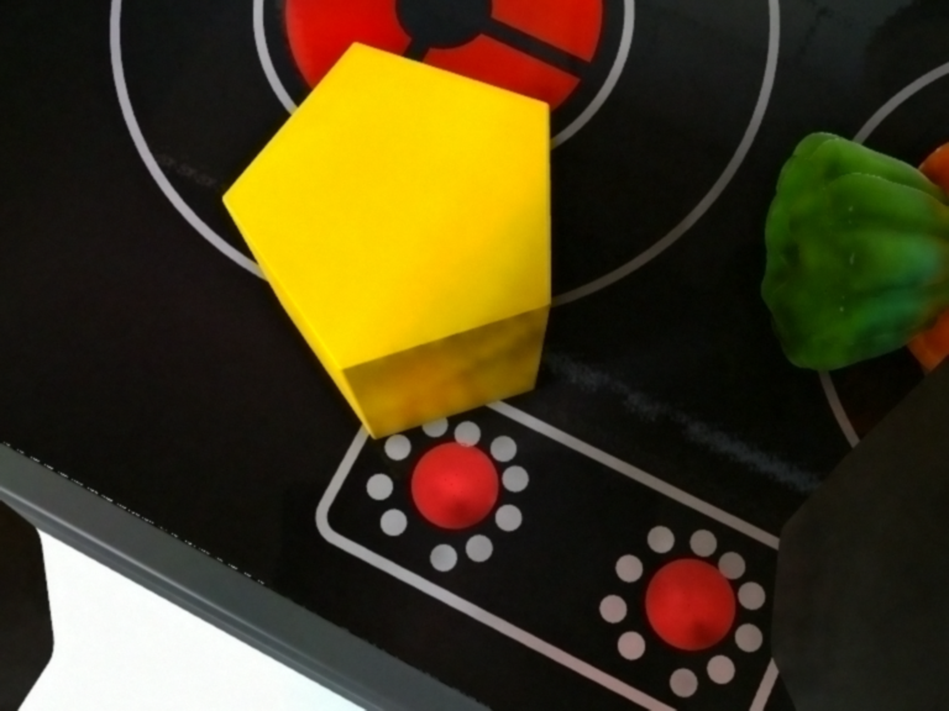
You're trying to reach the surface at column 256, row 264. Move left or right?
A) left
B) right
=> A
In 3D, how far are the fingertips from the yellow block at column 407, row 295?
A) 0.041 m
B) 0.063 m
C) 0.096 m
=> A
The surface at column 164, row 235 — how much sideways and how much up or down to line up?
A) right: 0.042 m, up: 0.013 m
B) left: 0.042 m, up: 0.013 m
=> B
In this picture, the surface at column 131, row 449 is left of the gripper or right?
A) left
B) right
=> A
In gripper-forward terms, how far away is the surface at column 256, row 264 from the tips?
A) 0.028 m
B) 0.016 m
C) 0.082 m
D) 0.048 m
=> C
how far do I still have to push forward to be even with the surface at column 164, row 235
A) 0.258 m
B) 0.085 m
C) 0.148 m
=> B
